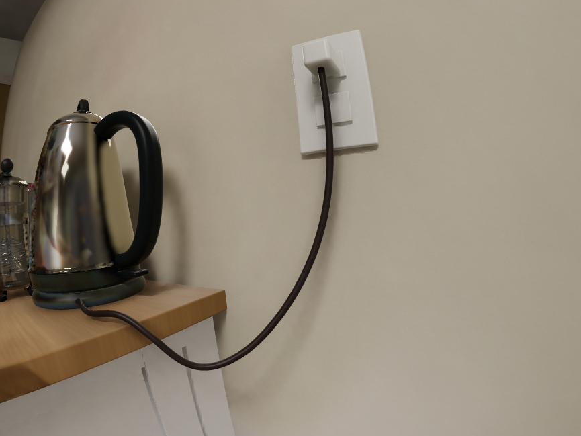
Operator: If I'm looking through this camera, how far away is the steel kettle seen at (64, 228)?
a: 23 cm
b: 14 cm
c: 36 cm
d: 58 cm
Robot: a: 23 cm
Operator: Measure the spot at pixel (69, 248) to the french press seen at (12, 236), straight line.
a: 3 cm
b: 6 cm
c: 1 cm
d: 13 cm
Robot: d: 13 cm
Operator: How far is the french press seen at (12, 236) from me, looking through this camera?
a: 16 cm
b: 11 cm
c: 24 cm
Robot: c: 24 cm
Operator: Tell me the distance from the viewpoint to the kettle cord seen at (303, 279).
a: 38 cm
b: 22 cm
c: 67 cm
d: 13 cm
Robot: b: 22 cm
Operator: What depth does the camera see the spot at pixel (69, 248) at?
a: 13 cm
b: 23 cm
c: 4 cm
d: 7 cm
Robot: b: 23 cm
